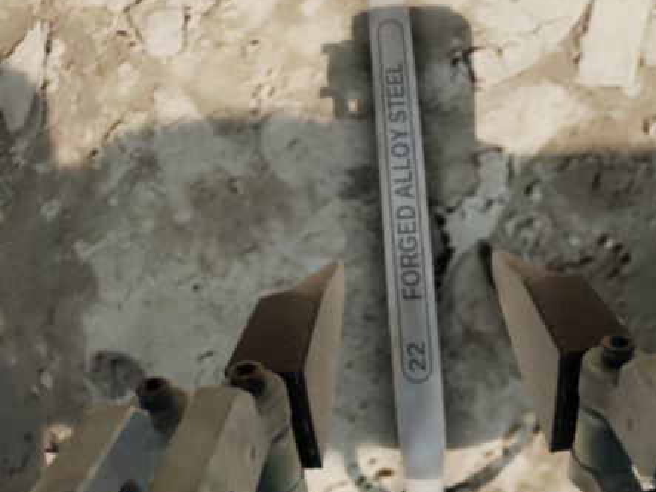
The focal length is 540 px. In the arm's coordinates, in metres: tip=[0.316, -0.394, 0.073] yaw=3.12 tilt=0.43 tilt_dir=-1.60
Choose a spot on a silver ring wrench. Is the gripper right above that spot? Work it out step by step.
Silver ring wrench: at (413, 375)
Going straight down, the gripper lands at: (415, 269)
Error right in the picture ≈ -0.003 m
Error up in the picture ≈ -0.035 m
Picture right, in the arm's axes = (cos(yaw), sin(yaw)) = (cos(3.12), sin(3.12)) = (-1.000, 0.022)
Picture up, in the arm's axes = (-sin(yaw), cos(yaw)) = (-0.022, -1.000)
Move = error right * picture right + error up * picture up = -0.003 * (-1.000, 0.022) + (-0.035) * (-0.022, -1.000) = (0.004, 0.035) m
New position = tip + move = (0.316, -0.394) + (0.004, 0.035) = (0.320, -0.359) m
Length of the move = sqrt(0.004^2 + 0.035^2) = 0.035 m
Lined up (within 0.02 m)? 0.035 >= 0.02, so no
